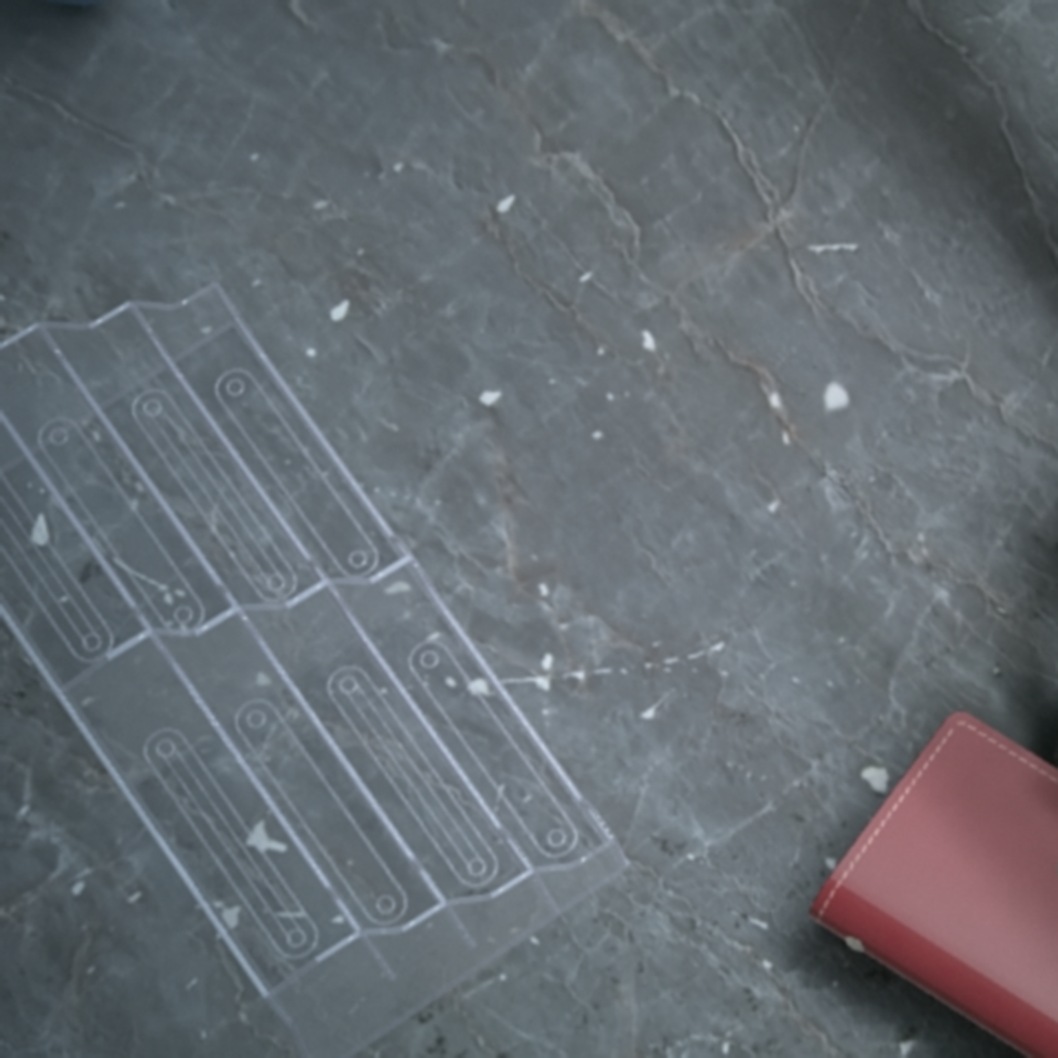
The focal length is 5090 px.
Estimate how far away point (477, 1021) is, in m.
1.387
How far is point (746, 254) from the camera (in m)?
1.461
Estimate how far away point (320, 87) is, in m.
1.480
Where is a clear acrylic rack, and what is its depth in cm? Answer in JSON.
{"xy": [353, 785], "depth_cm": 136.2}
